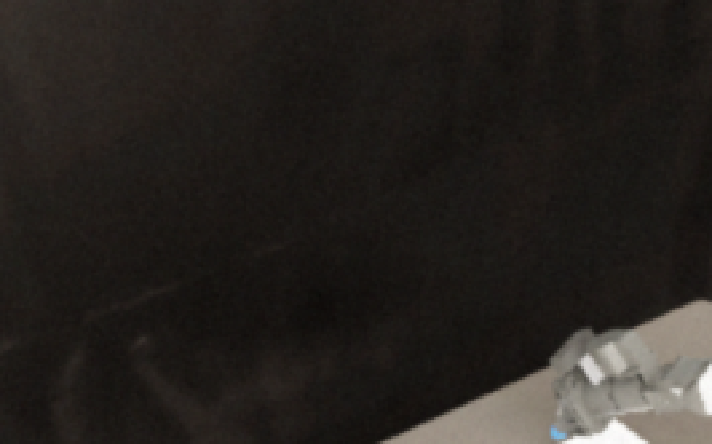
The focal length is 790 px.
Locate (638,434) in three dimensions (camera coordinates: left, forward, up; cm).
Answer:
(-49.4, 156.1, -39.4)

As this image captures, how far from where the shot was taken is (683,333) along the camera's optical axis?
1.800 m

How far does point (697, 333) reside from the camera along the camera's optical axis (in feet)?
5.896

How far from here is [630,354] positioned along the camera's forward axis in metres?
1.244

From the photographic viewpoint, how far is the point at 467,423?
1607mm

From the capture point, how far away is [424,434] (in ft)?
5.209

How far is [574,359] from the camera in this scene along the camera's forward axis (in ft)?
4.281

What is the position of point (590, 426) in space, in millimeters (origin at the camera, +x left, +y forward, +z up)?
(-352, 1330, -327)

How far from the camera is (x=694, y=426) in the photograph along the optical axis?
1571mm

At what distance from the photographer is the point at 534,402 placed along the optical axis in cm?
164.8

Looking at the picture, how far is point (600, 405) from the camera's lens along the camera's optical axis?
1308 mm
